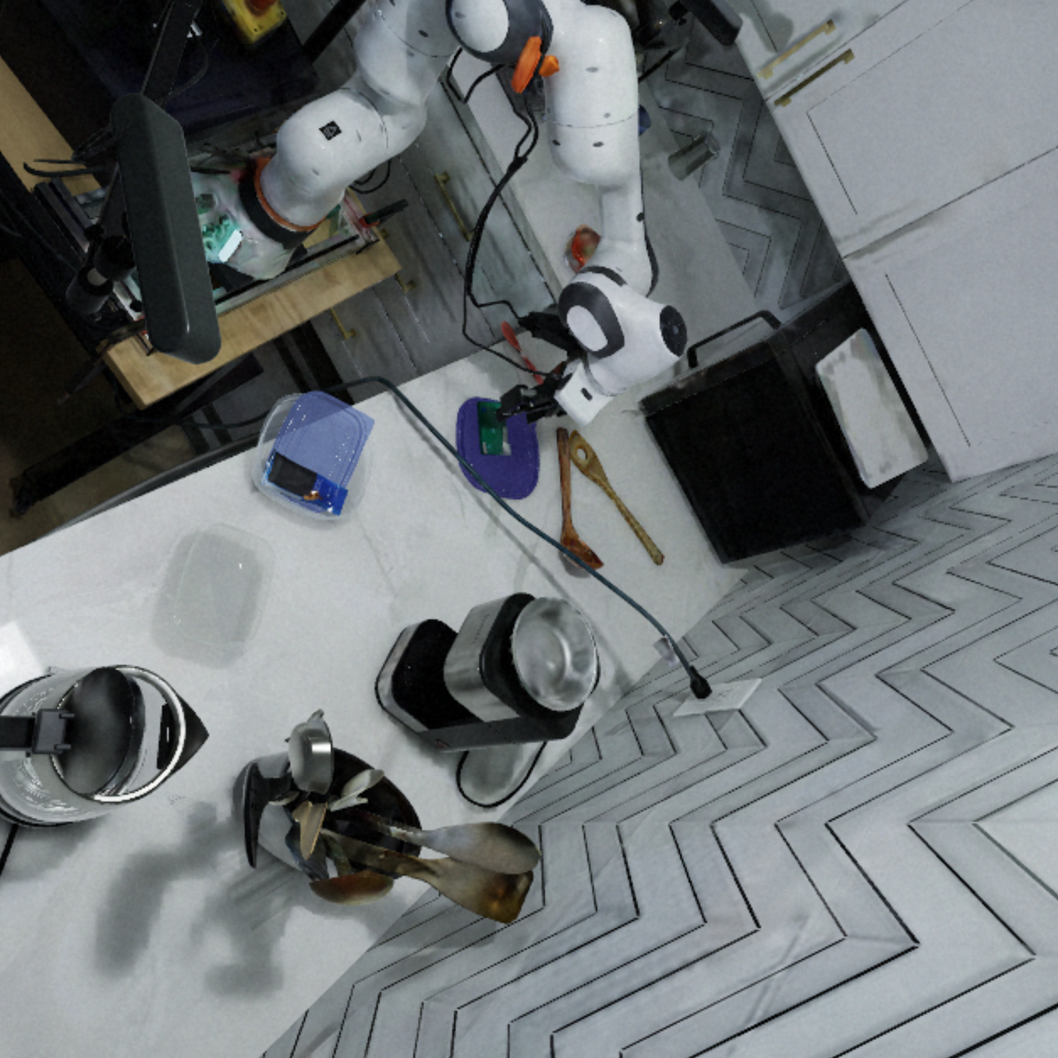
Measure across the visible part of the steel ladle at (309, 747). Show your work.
Real size ≈ 6.4 cm
Opposite edges: (306, 722), (316, 791)
Size in pixels = √((316 − 306)² + (791 − 722)²) = 70 px
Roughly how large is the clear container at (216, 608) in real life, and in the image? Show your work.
Real size ≈ 15.5 cm
Opposite edges: (209, 645), (244, 525)
Size in pixels = √((244 − 209)² + (645 − 525)²) = 125 px
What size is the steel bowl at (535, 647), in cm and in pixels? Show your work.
Real size ≈ 13.7 cm
Opposite edges: (552, 597), (552, 710)
Size in pixels = 710 − 597 = 113 px
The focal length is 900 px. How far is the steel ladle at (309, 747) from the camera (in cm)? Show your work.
Depth = focal length × real size ÷ size in pixels = 900 × 6.4 ÷ 70 = 82.3 cm
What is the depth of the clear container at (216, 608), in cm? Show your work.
Depth = focal length × real size ÷ size in pixels = 900 × 15.5 ÷ 125 = 111.6 cm
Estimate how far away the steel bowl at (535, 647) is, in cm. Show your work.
Depth = focal length × real size ÷ size in pixels = 900 × 13.7 ÷ 113 = 109.1 cm
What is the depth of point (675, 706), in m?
1.383
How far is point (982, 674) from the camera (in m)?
1.024
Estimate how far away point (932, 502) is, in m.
1.694
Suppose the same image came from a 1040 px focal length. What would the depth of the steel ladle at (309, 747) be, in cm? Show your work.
Depth = focal length × real size ÷ size in pixels = 1040 × 6.4 ÷ 70 = 95.1 cm
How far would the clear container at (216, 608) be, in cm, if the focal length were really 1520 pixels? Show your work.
Depth = focal length × real size ÷ size in pixels = 1520 × 15.5 ÷ 125 = 188.5 cm
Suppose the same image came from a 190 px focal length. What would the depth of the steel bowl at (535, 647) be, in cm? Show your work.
Depth = focal length × real size ÷ size in pixels = 190 × 13.7 ÷ 113 = 23.0 cm
